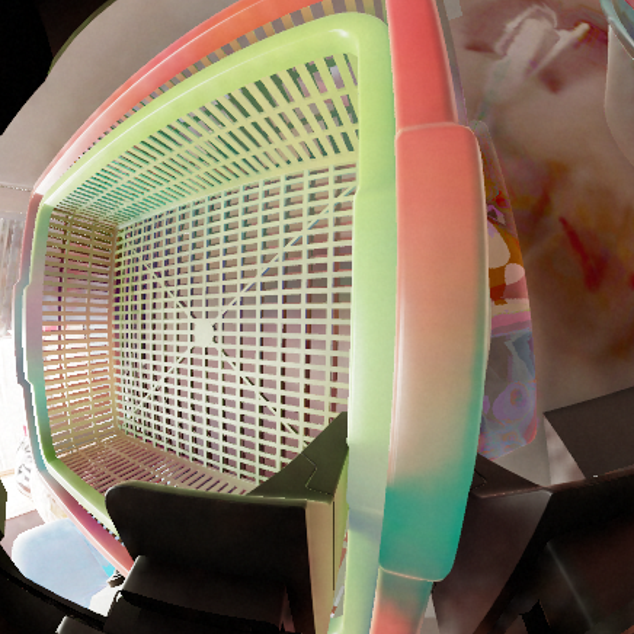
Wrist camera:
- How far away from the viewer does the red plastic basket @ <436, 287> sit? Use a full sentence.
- The depth of the red plastic basket @ <436, 287> is 5.1 centimeters.
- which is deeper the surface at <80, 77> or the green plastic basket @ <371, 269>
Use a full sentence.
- Of the surface at <80, 77> and the green plastic basket @ <371, 269>, the one farther from the camera is the surface at <80, 77>.
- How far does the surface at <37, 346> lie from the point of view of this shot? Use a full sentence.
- In camera coordinates, the surface at <37, 346> has a depth of 21.2 centimeters.
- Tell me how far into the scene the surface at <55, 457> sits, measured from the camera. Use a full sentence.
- The camera sees the surface at <55, 457> at a depth of 21.0 centimeters.
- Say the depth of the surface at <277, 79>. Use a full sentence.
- Measured from the camera, the surface at <277, 79> is 12.3 centimeters away.
